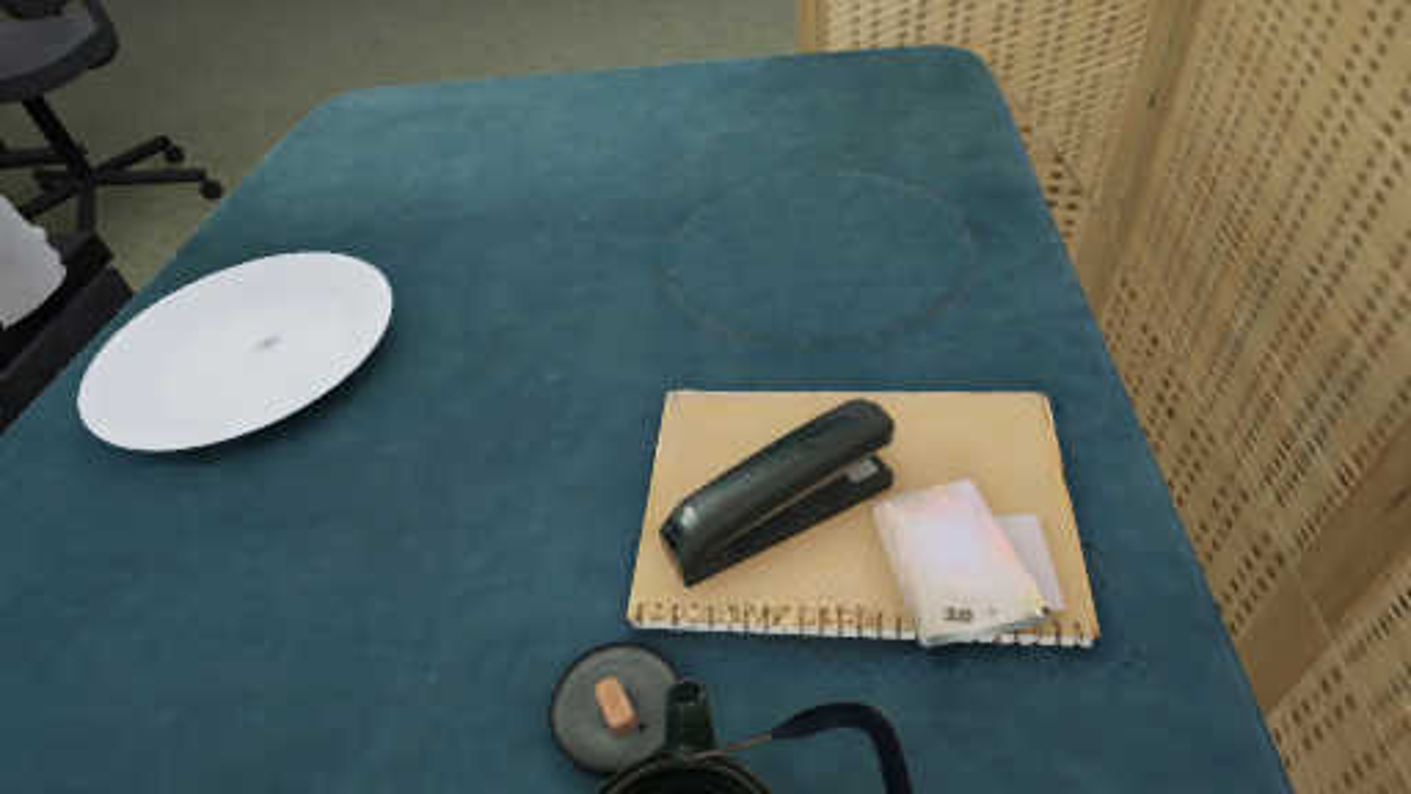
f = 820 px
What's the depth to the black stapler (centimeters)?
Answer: 37.5 cm
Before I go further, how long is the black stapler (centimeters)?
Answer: 12.3 cm
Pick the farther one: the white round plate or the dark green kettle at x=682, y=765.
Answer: the white round plate
